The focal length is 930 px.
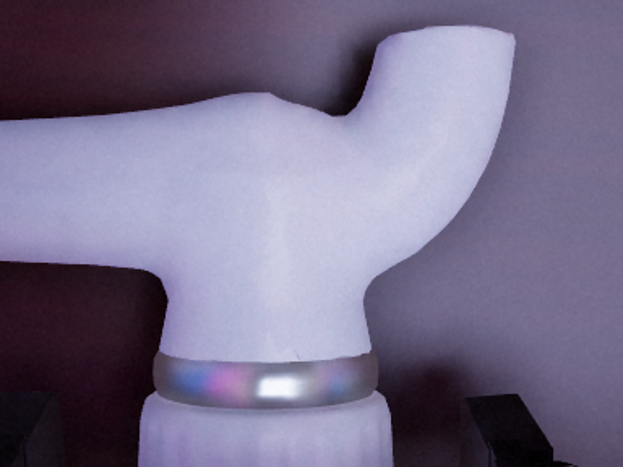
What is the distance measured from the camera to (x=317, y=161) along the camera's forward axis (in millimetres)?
128

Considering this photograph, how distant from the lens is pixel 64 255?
136 mm

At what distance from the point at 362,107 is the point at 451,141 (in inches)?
0.57

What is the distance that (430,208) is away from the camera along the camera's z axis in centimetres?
13.2

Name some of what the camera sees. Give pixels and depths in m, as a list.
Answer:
- white faucet [262,250]: 0.126 m

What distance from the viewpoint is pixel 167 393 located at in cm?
13.0

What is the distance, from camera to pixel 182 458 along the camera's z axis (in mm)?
125

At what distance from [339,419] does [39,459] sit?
4.2 cm

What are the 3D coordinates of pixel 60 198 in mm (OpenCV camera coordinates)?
(-35, -5, 130)

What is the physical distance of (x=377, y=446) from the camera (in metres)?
0.131

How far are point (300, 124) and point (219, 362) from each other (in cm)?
3.5

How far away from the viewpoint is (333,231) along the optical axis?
0.128 meters

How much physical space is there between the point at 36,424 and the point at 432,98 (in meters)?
0.071

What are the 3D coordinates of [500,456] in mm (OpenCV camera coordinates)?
(24, 29, 121)

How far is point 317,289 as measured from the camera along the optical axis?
5.06 inches
